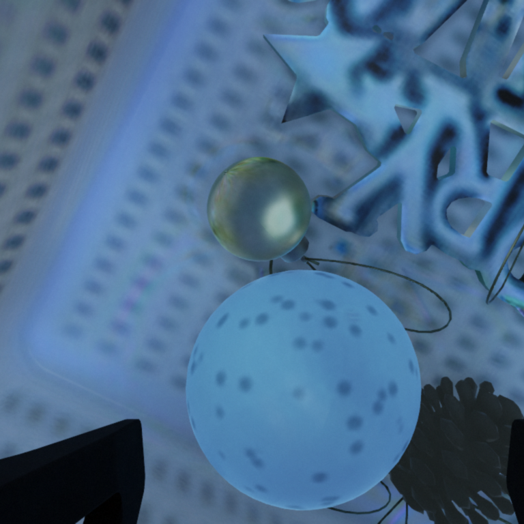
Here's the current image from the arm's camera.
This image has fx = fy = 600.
left or right to line up w/ the speckled blue ball ornament at (268,387)?
left
The small pearly ball ornament at (256,207) is on the left or the right of the end effector?
left
Ignoring left-right and up-down, how far ahead of the fingers along the gripper's pointing direction is the speckled blue ball ornament at (268,387)? Spell it out.
fourteen millimetres
Along the gripper's forward direction, how far do the fingertips have left to the small pearly ball ornament at (256,207)? Spell it out.
forty-four millimetres
Shift needed to aim at the spot at (18,275), excluding any forward motion? Spell it out.
left by eighty millimetres / up by nineteen millimetres
